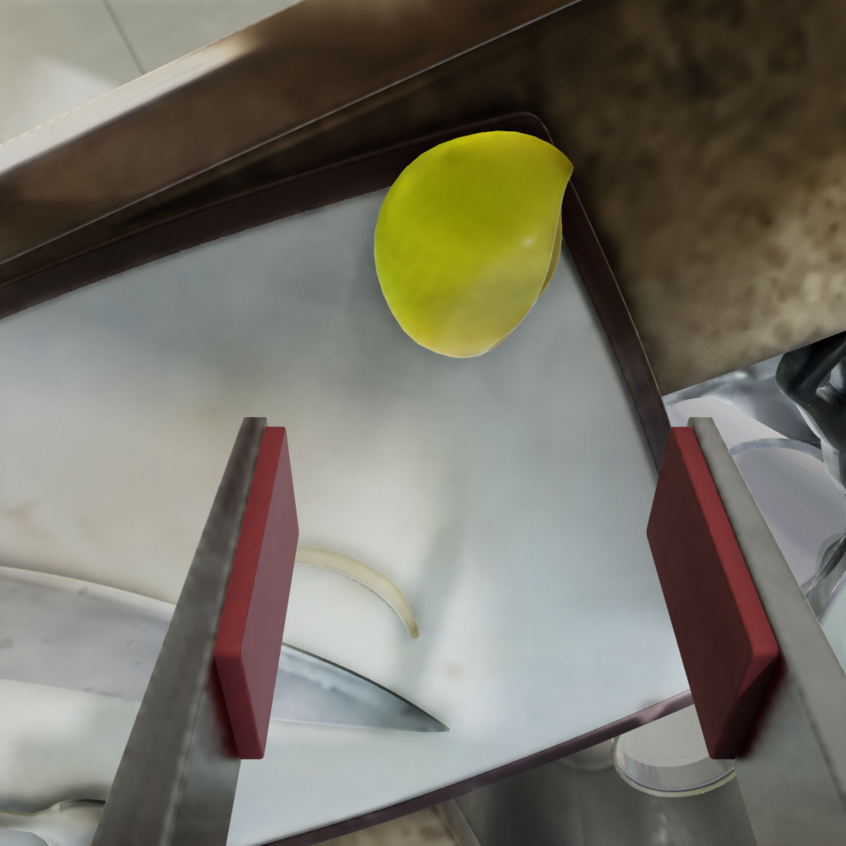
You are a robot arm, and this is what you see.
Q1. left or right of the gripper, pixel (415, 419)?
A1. Left.

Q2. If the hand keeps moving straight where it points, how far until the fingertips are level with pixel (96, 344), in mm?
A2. 101mm.

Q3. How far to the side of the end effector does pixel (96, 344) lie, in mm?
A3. 100mm to the left.

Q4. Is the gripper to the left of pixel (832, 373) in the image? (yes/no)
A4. Yes.

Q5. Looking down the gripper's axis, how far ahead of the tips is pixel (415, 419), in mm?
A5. 96mm.

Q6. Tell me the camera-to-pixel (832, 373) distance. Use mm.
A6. 292mm.

